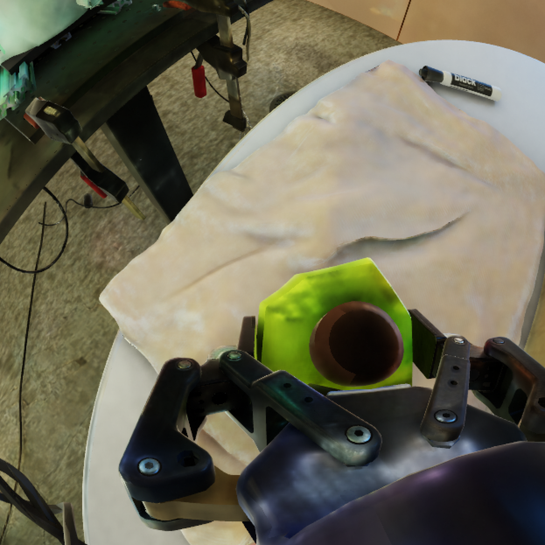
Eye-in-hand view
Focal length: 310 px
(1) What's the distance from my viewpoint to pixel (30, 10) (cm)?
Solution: 18.4 centimetres
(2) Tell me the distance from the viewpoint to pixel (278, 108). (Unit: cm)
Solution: 27.4 centimetres
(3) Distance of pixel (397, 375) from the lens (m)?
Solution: 0.138 metres
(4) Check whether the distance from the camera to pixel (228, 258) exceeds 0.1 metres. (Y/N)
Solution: Y
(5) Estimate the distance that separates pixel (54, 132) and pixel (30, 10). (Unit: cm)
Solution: 19.0 centimetres
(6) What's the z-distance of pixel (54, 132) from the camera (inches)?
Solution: 8.2 inches
